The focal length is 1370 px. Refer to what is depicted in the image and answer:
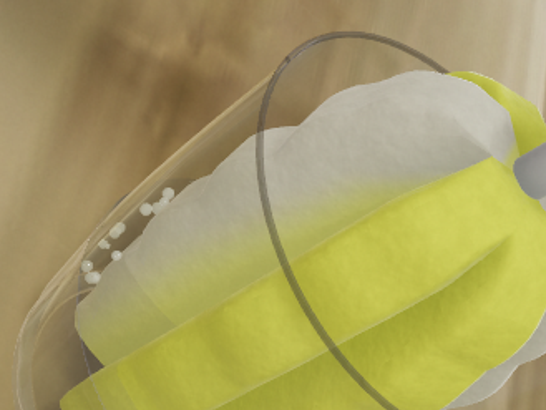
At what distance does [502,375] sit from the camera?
221 mm

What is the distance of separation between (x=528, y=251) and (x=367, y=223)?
2.4cm

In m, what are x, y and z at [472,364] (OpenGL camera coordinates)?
(0.030, -0.024, -0.205)

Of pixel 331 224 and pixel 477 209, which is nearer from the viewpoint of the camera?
pixel 477 209

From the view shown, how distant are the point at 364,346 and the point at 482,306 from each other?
0.02m

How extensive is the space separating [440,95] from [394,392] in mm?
45

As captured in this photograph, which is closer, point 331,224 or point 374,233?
point 374,233

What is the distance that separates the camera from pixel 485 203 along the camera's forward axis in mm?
197

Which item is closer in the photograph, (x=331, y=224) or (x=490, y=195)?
(x=490, y=195)

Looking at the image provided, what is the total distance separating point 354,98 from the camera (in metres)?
0.21

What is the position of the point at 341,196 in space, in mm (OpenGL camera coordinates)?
(11, 1, -217)

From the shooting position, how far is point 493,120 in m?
0.21

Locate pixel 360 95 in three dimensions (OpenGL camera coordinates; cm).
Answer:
(1.4, 1.7, -21.5)

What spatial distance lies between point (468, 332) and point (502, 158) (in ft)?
0.09

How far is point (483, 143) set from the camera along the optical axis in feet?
0.66

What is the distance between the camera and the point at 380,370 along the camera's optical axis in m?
0.21

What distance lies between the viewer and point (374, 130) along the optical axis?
208 millimetres

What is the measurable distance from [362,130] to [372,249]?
0.02 metres

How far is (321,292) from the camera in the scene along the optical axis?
20.3 centimetres

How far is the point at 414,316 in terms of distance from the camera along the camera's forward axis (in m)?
0.20
